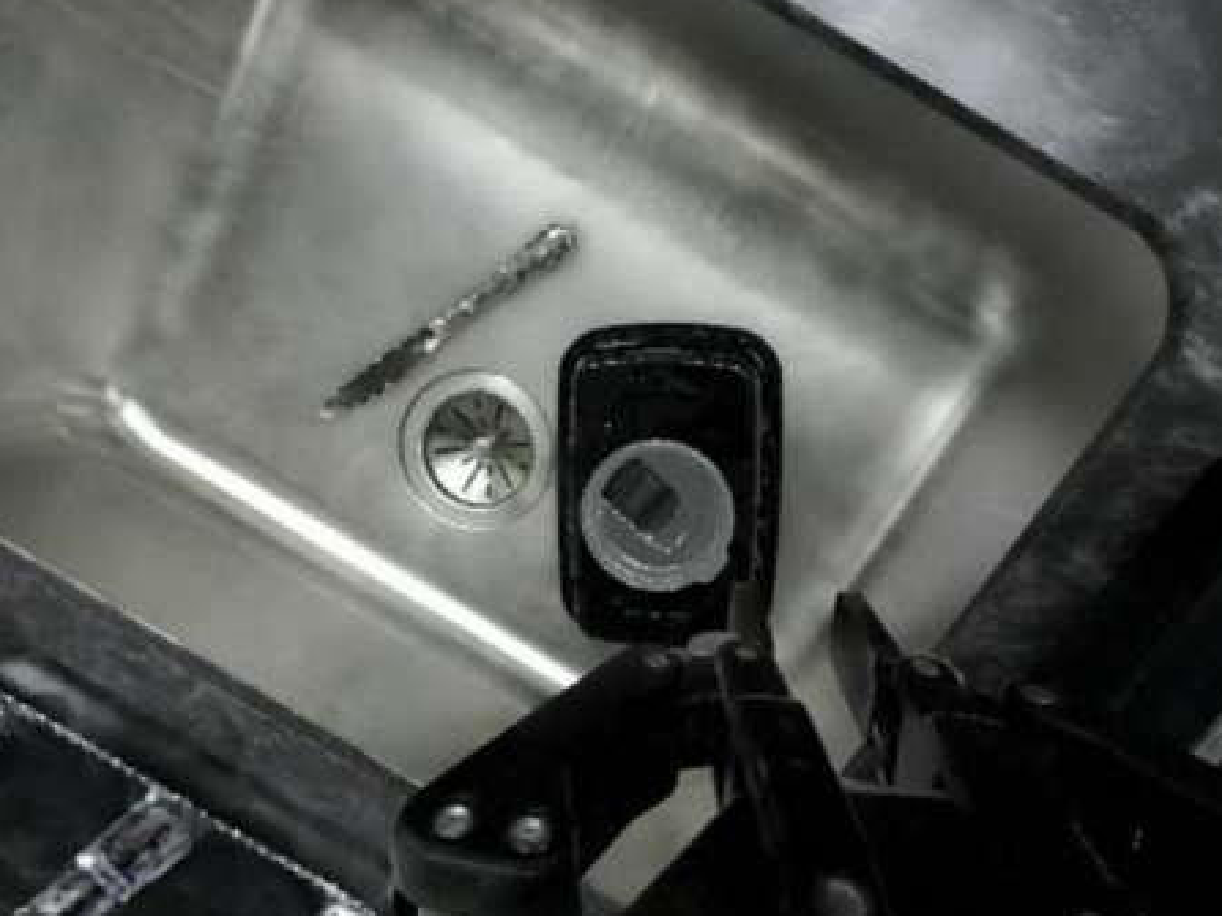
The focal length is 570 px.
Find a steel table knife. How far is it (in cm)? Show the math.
Pixel: (359, 392)
Edge pixels: (328, 418), (573, 227)
Apparent span = √((573 − 328)² + (418 − 227)²) = 311 px
Actual span ≈ 22.2 cm
Distance from the camera = focal length × actual span / apparent span = 570 × 22.2 / 311 = 40.7 cm
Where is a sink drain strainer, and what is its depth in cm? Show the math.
Pixel: (471, 458)
Edge pixels: (481, 391), (481, 502)
Apparent span = 502 − 391 = 111 px
Actual span ≈ 8.2 cm
Distance from the camera = focal length × actual span / apparent span = 570 × 8.2 / 111 = 42.1 cm
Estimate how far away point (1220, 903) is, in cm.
8.5
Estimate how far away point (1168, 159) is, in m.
0.21
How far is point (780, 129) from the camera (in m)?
0.34
